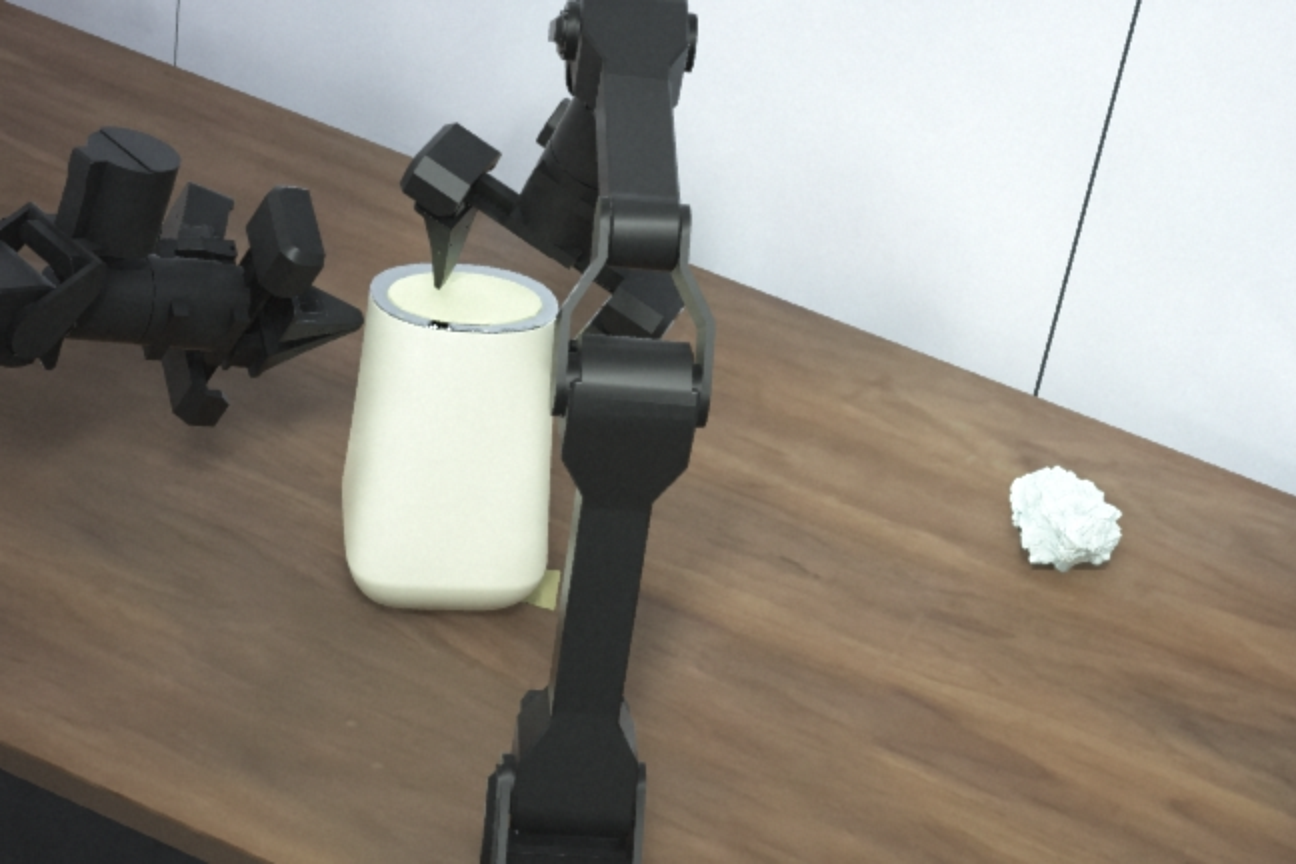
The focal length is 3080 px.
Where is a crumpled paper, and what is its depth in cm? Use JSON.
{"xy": [1055, 525], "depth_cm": 211.9}
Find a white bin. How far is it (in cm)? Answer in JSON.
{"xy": [455, 533], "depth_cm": 196.6}
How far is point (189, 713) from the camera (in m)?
1.907
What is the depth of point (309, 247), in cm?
188.5
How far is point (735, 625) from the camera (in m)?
2.058
